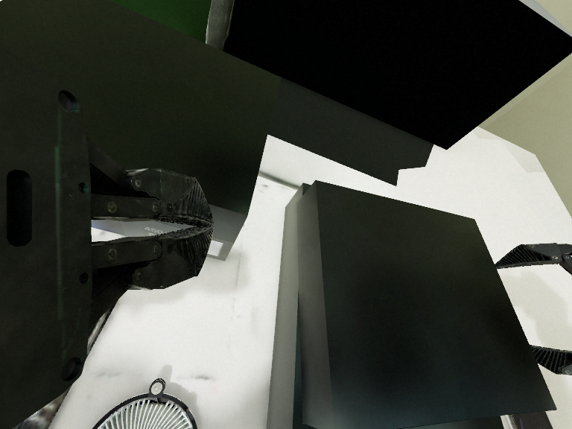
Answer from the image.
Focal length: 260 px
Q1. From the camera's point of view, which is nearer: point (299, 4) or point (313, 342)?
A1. Point (313, 342).

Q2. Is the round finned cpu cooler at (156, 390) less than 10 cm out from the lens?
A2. Nope.

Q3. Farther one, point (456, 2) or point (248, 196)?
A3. Point (456, 2).

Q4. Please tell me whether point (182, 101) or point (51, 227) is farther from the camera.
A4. Point (182, 101).

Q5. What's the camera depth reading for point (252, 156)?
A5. 28 cm.

